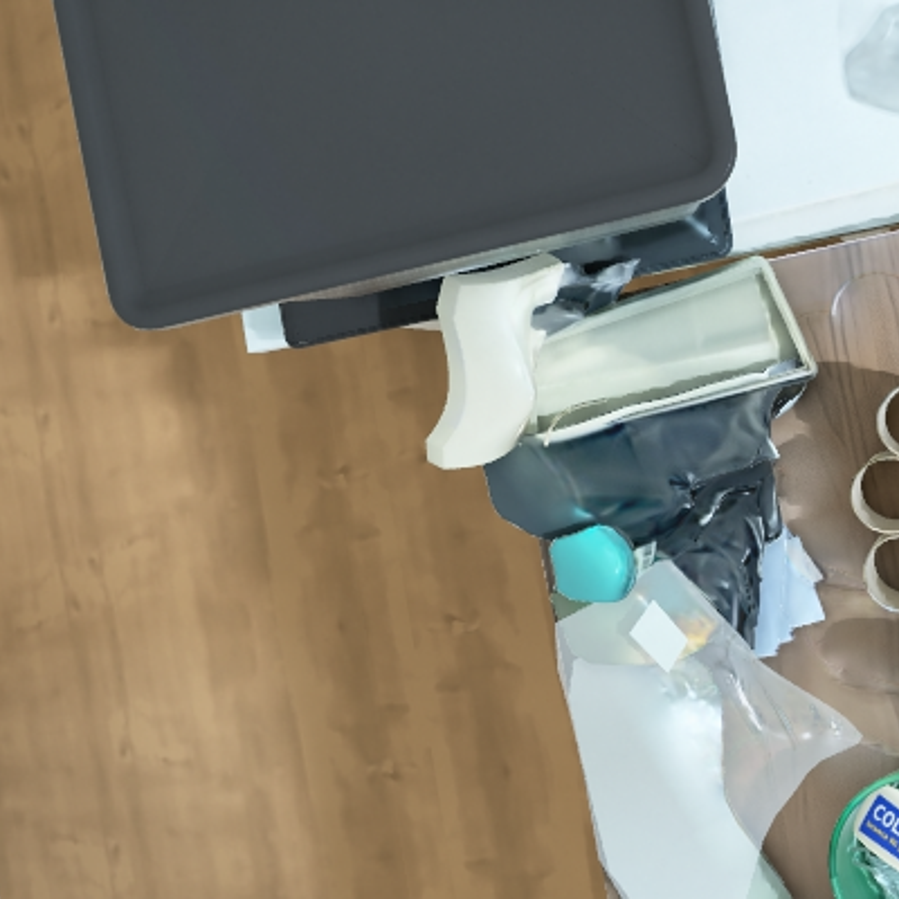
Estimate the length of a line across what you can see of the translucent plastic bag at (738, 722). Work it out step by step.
Actual size: about 21.6 cm
Endpoints: (580, 757), (826, 704)
Size in the image = sqrt((826 - 580)^2 + (757 - 704)^2) = 252 px
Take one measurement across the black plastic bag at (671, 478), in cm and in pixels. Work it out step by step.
Actual size: about 22.8 cm
Endpoints: (519, 442), (779, 505)
Size in the image = sqrt((779 - 519)^2 + (505 - 442)^2) = 268 px
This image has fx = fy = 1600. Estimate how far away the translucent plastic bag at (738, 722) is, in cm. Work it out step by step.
Distance = focal length * actual size / size in the image = 1600 * 21.6 / 252 = 137.1 cm
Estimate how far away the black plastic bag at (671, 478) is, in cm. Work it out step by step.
Distance = focal length * actual size / size in the image = 1600 * 22.8 / 268 = 136.1 cm
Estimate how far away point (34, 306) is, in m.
2.487
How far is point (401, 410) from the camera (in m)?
2.285
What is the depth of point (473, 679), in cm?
226.7
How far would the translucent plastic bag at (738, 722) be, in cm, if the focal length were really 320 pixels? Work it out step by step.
Distance = focal length * actual size / size in the image = 320 * 21.6 / 252 = 27.4 cm
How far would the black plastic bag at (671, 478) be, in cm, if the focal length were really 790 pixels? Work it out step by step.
Distance = focal length * actual size / size in the image = 790 * 22.8 / 268 = 67.2 cm
